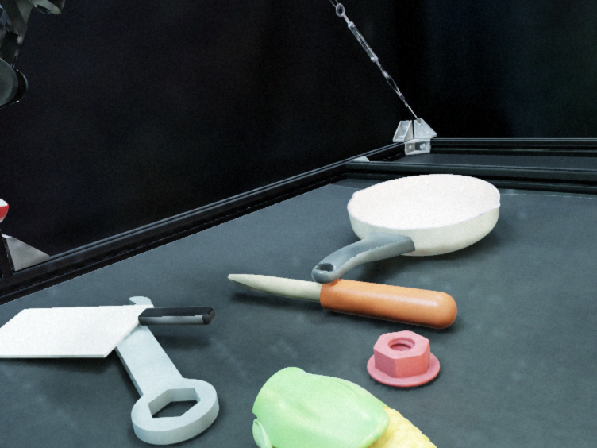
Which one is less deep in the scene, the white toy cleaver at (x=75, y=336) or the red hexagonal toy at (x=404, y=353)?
the red hexagonal toy
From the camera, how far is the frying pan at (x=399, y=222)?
around 465 millimeters
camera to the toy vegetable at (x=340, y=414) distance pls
around 163 millimeters
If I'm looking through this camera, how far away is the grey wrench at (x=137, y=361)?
around 282 millimeters
